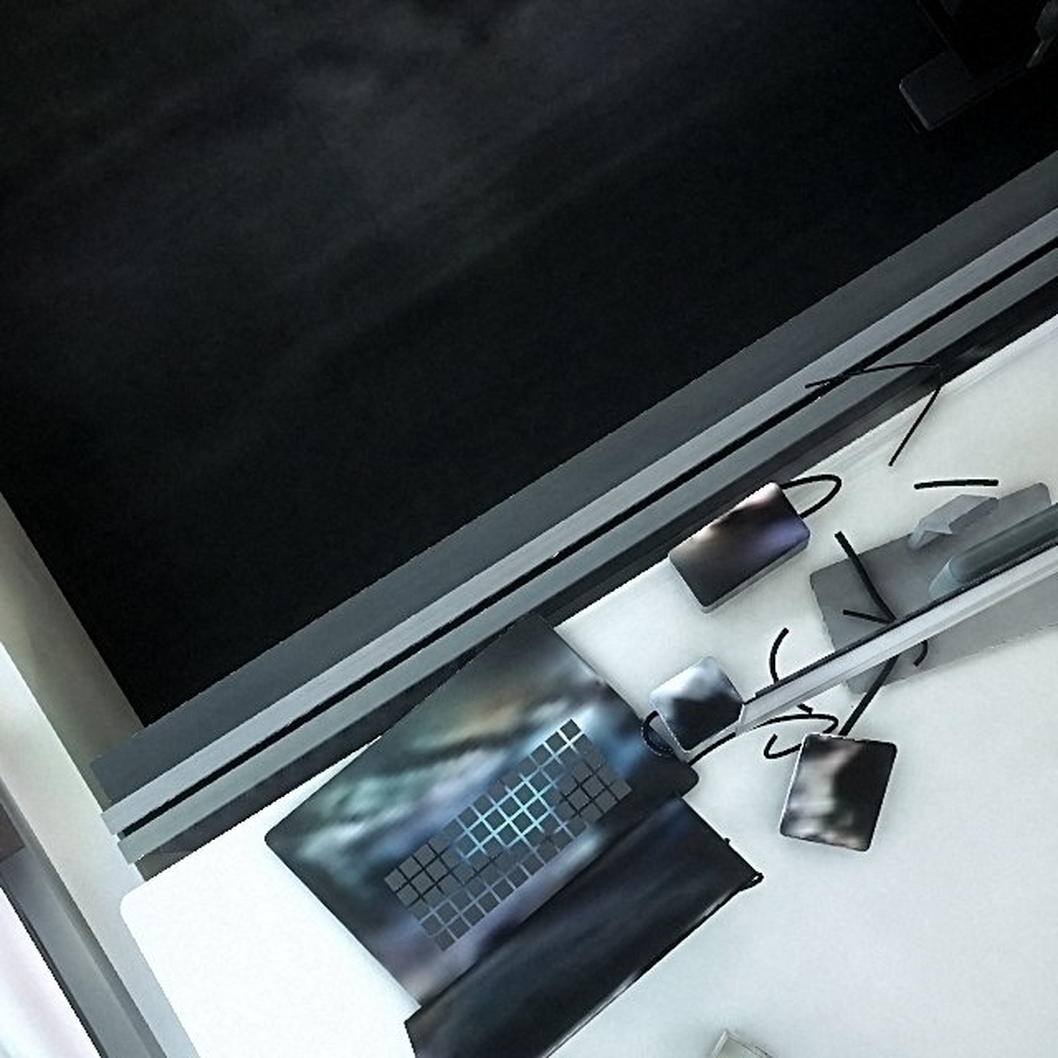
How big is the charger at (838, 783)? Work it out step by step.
Physical size ~ 10.7 cm
Opposite edges: (821, 844), (852, 737)
Size in pixels = sqrt((852 - 821)**2 + (844 - 737)**2) = 111 px
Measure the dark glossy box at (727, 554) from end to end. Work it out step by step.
Physical size ~ 13.1 cm
Opposite edges: (682, 585), (795, 510)
Size in pixels = sqrt((795 - 682)**2 + (585 - 510)**2) = 136 px
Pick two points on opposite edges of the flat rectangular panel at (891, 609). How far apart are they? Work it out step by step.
Physical size ~ 13.1 cm
Opposite edges: (870, 549), (915, 674)
Size in pixels = sqrt((915 - 870)**2 + (674 - 549)**2) = 133 px
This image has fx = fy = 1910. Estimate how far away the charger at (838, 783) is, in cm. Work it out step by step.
Distance from the camera = focal length * physical size / size in pixels = 1910 * 10.7 / 111 = 184.1 cm
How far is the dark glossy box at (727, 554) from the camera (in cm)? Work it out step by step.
Distance from the camera = focal length * physical size / size in pixels = 1910 * 13.1 / 136 = 184.0 cm
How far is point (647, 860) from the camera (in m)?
1.808
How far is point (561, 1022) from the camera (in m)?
1.686
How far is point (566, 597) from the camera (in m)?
2.178
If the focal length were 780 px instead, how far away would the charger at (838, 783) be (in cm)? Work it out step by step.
Distance from the camera = focal length * physical size / size in pixels = 780 * 10.7 / 111 = 75.2 cm
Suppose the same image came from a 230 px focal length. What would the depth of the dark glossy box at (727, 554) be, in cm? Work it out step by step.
Distance from the camera = focal length * physical size / size in pixels = 230 * 13.1 / 136 = 22.2 cm
